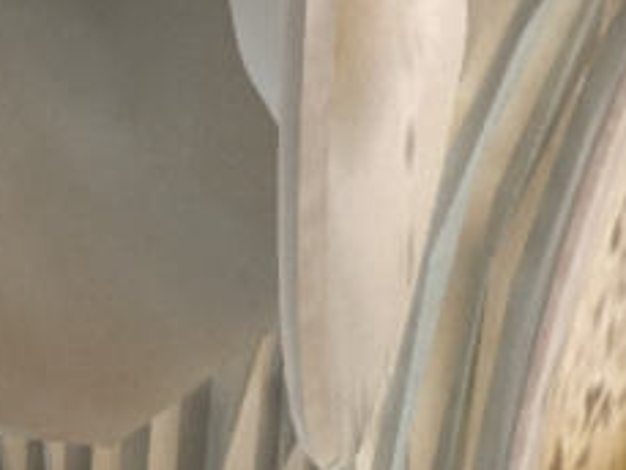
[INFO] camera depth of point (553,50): 34.7 centimeters
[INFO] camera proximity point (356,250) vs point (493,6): point (356,250)
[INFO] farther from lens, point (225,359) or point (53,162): point (225,359)
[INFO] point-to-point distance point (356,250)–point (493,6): 12.8 centimeters
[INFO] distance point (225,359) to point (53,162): 5.4 centimeters
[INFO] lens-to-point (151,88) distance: 26.4 centimeters
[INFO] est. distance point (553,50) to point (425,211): 6.1 centimeters
